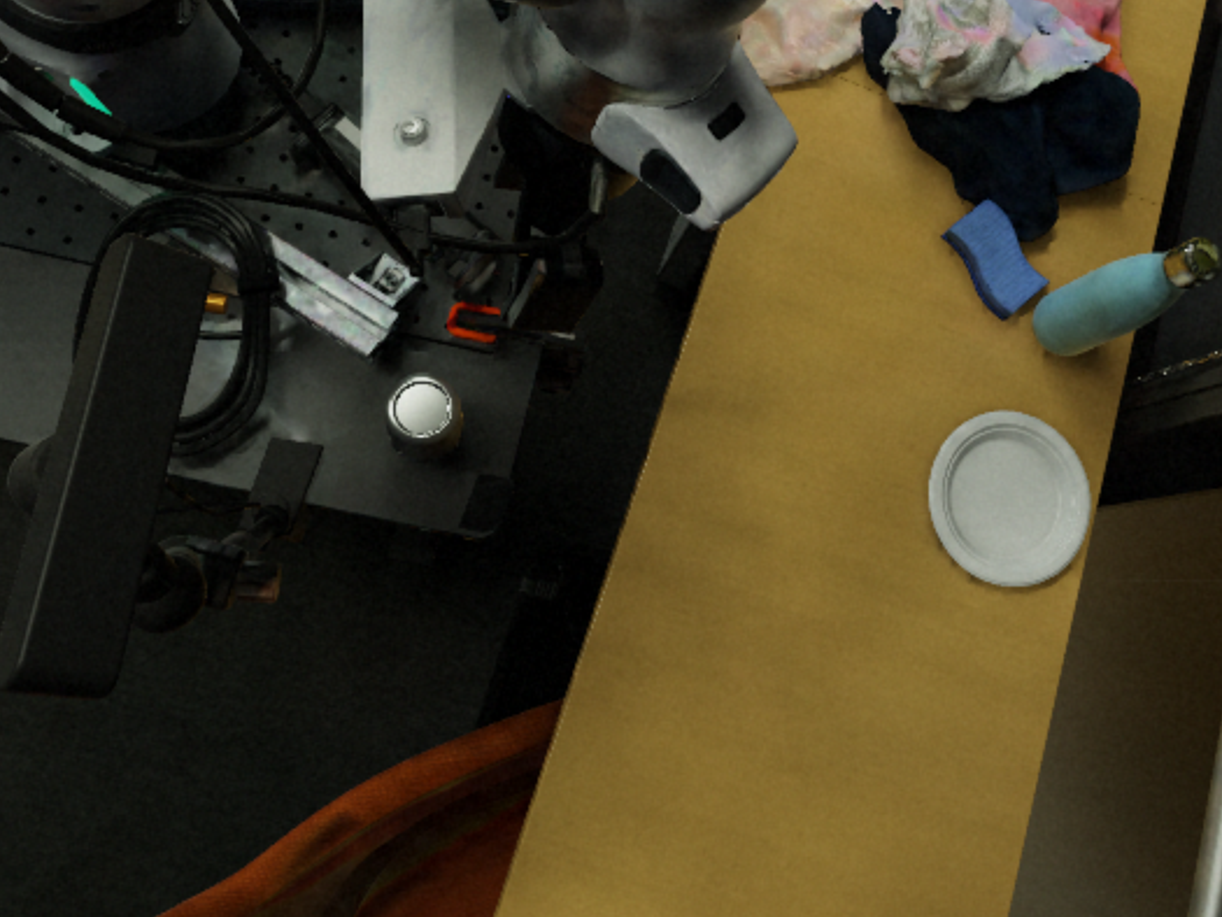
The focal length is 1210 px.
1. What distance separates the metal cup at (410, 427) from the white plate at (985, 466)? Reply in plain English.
It comes to 60.1 cm.
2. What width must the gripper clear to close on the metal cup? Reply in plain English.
5.4 cm wide.
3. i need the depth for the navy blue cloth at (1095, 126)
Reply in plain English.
It's about 125.3 cm away.
